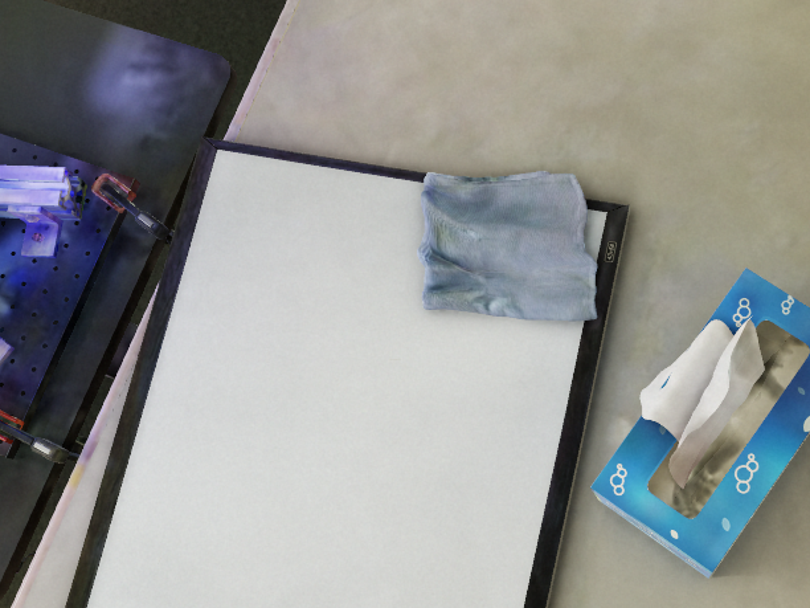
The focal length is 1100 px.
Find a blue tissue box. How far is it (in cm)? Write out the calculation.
Position in the image: (801, 384)
Edge pixels: (648, 534), (806, 305)
Apparent size = sqrt((806 - 648)**2 + (534 - 305)**2) = 278 px
Physical size ~ 22.8 cm
Depth = focal length * physical size / apparent size = 1100 * 22.8 / 278 = 90.2 cm
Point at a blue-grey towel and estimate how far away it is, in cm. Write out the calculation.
Position in the image: (489, 236)
Edge pixels: (421, 242), (584, 247)
Apparent size = sqrt((584 - 421)**2 + (247 - 242)**2) = 163 px
Physical size ~ 15.2 cm
Depth = focal length * physical size / apparent size = 1100 * 15.2 / 163 = 102.6 cm
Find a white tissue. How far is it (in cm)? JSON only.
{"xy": [682, 411], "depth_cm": 89.2}
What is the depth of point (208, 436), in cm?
102.8
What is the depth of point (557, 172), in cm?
105.8
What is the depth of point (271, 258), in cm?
106.0
